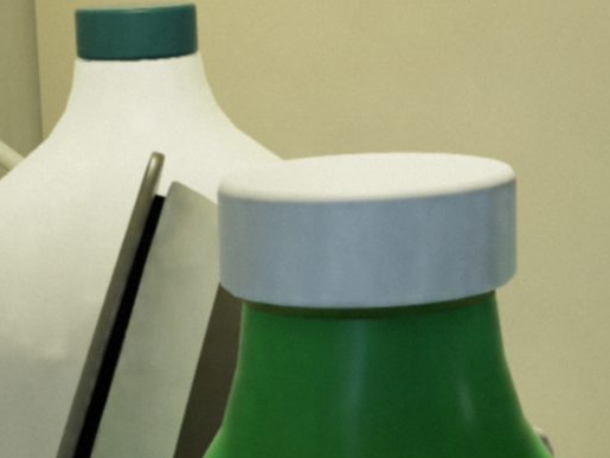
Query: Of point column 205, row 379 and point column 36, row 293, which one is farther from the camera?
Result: That's point column 36, row 293.
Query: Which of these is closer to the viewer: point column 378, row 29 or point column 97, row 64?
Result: Pretty sure it's point column 97, row 64.
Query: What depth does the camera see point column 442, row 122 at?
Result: Roughly 115.9 cm.
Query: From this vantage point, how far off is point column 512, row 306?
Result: It's 116.7 cm away.
